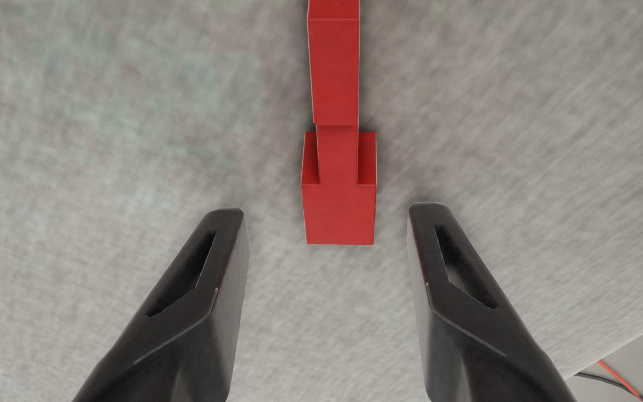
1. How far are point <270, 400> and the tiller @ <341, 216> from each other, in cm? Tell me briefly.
Point <270, 400> and the tiller @ <341, 216> sit about 8.0 centimetres from each other.
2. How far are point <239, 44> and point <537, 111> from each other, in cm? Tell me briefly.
Point <239, 44> and point <537, 111> sit about 4.1 centimetres from each other.
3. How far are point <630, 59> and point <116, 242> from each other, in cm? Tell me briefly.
Point <630, 59> and point <116, 242> sit about 8.7 centimetres from each other.
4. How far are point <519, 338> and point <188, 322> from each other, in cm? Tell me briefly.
Point <519, 338> and point <188, 322> sit about 3.6 centimetres from each other.
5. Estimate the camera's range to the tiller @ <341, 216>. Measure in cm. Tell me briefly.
In camera coordinates, the tiller @ <341, 216> has a depth of 9.0 centimetres.
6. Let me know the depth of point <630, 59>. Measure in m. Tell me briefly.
Point <630, 59> sits 0.082 metres from the camera.
